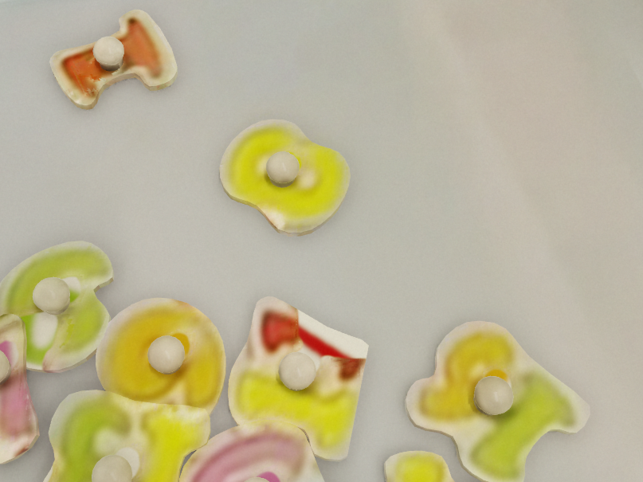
### What's the range from the camera to the spot at pixel 37,439? Give it in inches. Round it.
10 inches

### Please compute the straight-line distance between the spot at pixel 37,439 and the spot at pixel 275,221. Give it in inches. Round it.
4 inches

### How far is the spot at pixel 417,413 away from the spot at pixel 59,470? Give it in inches. Round it.
4 inches

### how far away is the spot at pixel 275,221 from the camera in this shot
Give it in inches. Round it.
11 inches

### does the spot at pixel 96,478 sit further than 14 inches away from the lens
no

### Which is closer: the spot at pixel 326,202, the spot at pixel 59,470?
the spot at pixel 59,470

